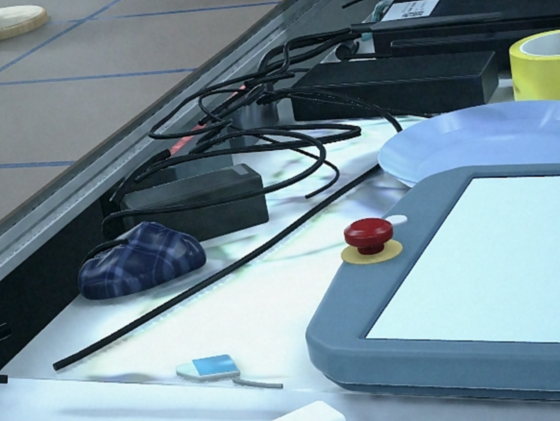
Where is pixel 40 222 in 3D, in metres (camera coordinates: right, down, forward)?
(-0.184, 0.009, 1.073)

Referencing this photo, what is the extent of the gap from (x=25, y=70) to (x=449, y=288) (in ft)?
2.254

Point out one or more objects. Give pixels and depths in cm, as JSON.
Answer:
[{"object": "teach pendant", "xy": [511, 313], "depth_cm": 80.8}, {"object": "blue white slab", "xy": [224, 366], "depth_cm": 88.8}, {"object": "light wooden cup stand", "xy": [16, 24], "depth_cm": 157.7}]

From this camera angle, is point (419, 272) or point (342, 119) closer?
point (419, 272)

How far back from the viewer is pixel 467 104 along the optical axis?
1.299 metres

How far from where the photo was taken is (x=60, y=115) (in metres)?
1.224

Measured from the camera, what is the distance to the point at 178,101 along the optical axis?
1.280 metres

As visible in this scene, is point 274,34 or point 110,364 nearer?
point 110,364

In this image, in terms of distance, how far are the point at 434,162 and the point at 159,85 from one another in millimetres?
264

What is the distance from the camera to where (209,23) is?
1465mm

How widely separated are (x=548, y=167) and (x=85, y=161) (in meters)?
0.368

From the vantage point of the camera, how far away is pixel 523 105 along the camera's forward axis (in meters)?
1.227

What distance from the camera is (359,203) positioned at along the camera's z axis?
3.712 ft

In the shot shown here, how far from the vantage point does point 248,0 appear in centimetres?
153.9

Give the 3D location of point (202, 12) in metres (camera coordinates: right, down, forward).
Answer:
(-0.084, -0.214, 1.520)

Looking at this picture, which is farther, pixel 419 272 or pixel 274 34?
pixel 274 34

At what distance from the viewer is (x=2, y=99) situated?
1314 mm

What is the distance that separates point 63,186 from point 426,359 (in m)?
0.415
